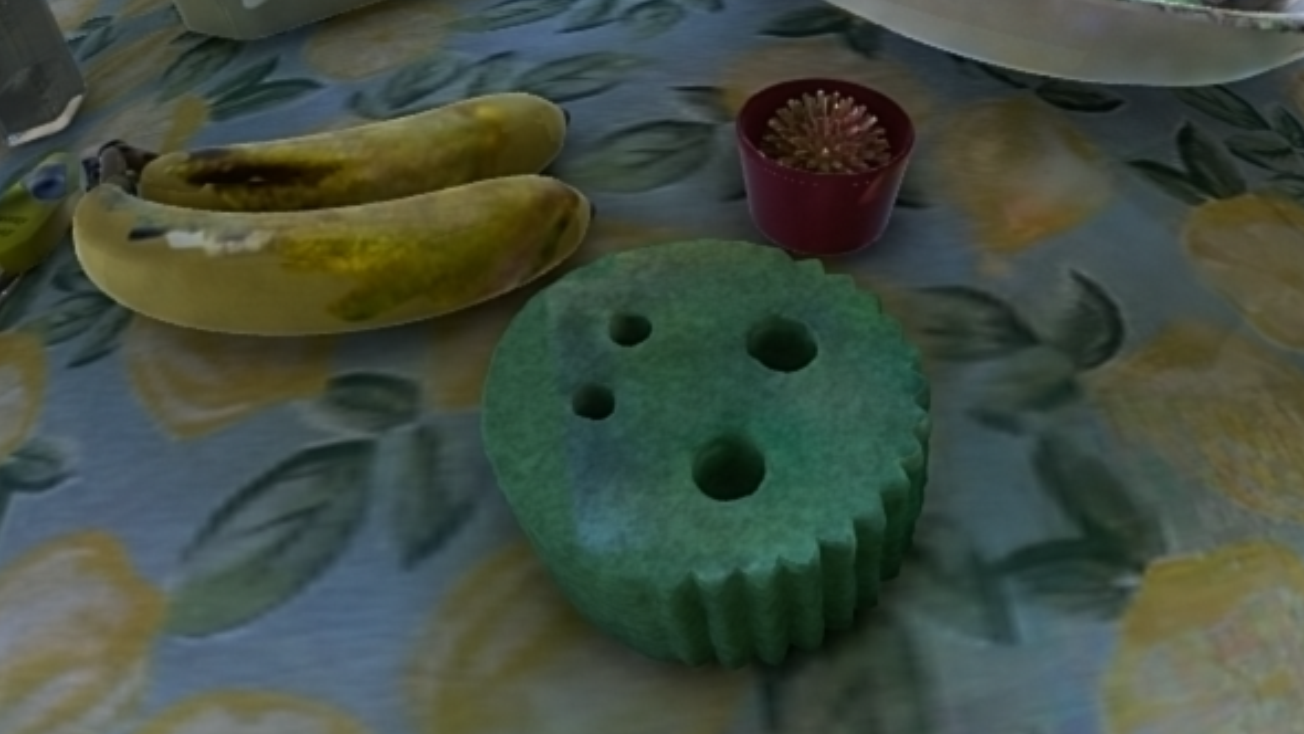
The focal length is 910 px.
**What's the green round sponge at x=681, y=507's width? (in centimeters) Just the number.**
9.0

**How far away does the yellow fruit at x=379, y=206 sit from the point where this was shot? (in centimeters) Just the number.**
24.6

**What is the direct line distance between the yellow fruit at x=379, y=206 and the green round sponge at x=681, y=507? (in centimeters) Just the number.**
13.1

